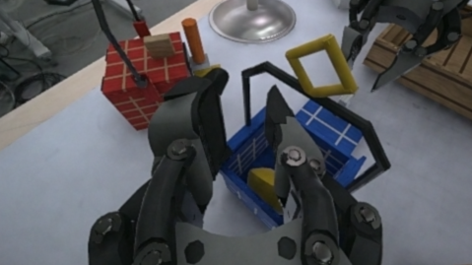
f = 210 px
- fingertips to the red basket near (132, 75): 10.3 centimeters.
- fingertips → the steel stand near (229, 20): 24.9 centimeters.
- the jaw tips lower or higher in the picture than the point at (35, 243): Higher.
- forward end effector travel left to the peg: 8.9 centimeters.
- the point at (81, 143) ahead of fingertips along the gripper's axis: 3.7 centimeters.
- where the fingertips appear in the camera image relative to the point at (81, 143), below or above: Above.
